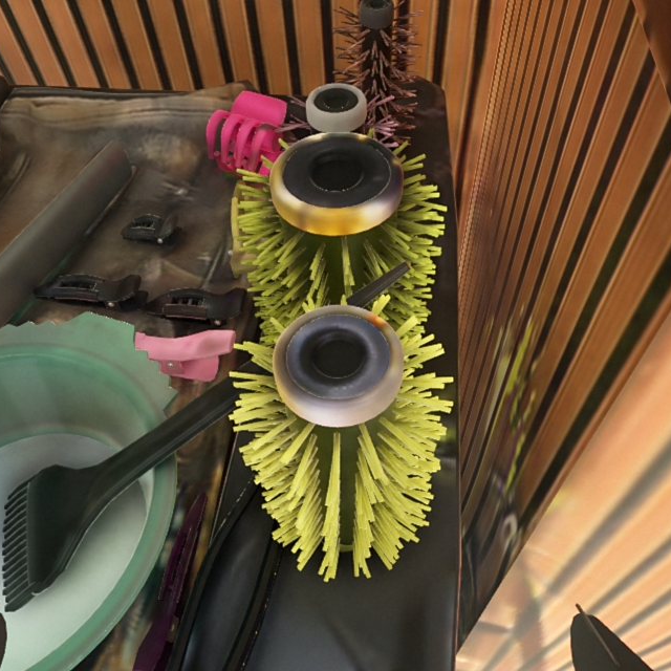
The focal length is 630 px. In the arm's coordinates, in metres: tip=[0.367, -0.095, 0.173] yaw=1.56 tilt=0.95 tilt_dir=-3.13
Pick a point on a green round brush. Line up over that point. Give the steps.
Green round brush: at (342, 434)
Where the gripper would land: below the image
Gap right in the image ≈ 0.005 m
Gap up in the image ≈ 0.050 m
Image right, in the arm's axes = (cos(yaw), sin(yaw)) = (cos(1.56), sin(1.56)) = (0.011, 1.000)
Image up, in the arm's axes = (-sin(yaw), cos(yaw)) = (-1.000, 0.011)
Move = gap right * image right + gap up * image up = 0.005 * (0.011, 1.000) + 0.050 * (-1.000, 0.011) = (-0.050, 0.006) m
Goal = tip + move = (0.367, -0.095) + (-0.050, 0.006) = (0.317, -0.089) m
Length of the move = sqrt((-0.050)^2 + 0.006^2) = 0.050 m
Lined up to begin with (within 0.02 m)? 0.050 >= 0.02, so no
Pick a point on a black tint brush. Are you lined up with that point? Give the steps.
Black tint brush: at (66, 513)
Where the gripper would land: below the image
Gap right in the image ≈ -0.093 m
Gap up in the image ≈ 0.062 m
Image right, in the arm's axes = (cos(yaw), sin(yaw)) = (cos(1.56), sin(1.56)) = (0.011, 1.000)
Image up, in the arm's axes = (-sin(yaw), cos(yaw)) = (-1.000, 0.011)
Move = gap right * image right + gap up * image up = -0.093 * (0.011, 1.000) + 0.062 * (-1.000, 0.011) = (-0.063, -0.092) m
Goal = tip + move = (0.367, -0.095) + (-0.063, -0.092) = (0.304, -0.187) m
Length of the move = sqrt((-0.063)^2 + (-0.092)^2) = 0.112 m
Lined up (within 0.02 m)? 0.112 >= 0.02, so no
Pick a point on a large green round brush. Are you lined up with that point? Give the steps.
Large green round brush: at (325, 239)
Where the gripper would land: below the image
Gap right in the image ≈ 0.001 m
Gap up in the image ≈ 0.114 m
Image right, in the arm's axes = (cos(yaw), sin(yaw)) = (cos(1.56), sin(1.56)) = (0.011, 1.000)
Image up, in the arm's axes = (-sin(yaw), cos(yaw)) = (-1.000, 0.011)
Move = gap right * image right + gap up * image up = 0.001 * (0.011, 1.000) + 0.114 * (-1.000, 0.011) = (-0.114, 0.002) m
Goal = tip + move = (0.367, -0.095) + (-0.114, 0.002) = (0.253, -0.093) m
Length of the move = sqrt((-0.114)^2 + 0.002^2) = 0.114 m
Lined up (within 0.02 m)? 0.114 >= 0.02, so no
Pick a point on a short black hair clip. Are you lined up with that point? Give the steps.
Short black hair clip: at (158, 228)
Where the gripper would land: below the image
Gap right in the image ≈ -0.098 m
Gap up in the image ≈ 0.232 m
Image right, in the arm's axes = (cos(yaw), sin(yaw)) = (cos(1.56), sin(1.56)) = (0.011, 1.000)
Image up, in the arm's axes = (-sin(yaw), cos(yaw)) = (-1.000, 0.011)
Move = gap right * image right + gap up * image up = -0.098 * (0.011, 1.000) + 0.232 * (-1.000, 0.011) = (-0.233, -0.095) m
Goal = tip + move = (0.367, -0.095) + (-0.233, -0.095) = (0.134, -0.190) m
Length of the move = sqrt((-0.233)^2 + (-0.095)^2) = 0.252 m
Lined up (within 0.02 m)? 0.252 >= 0.02, so no
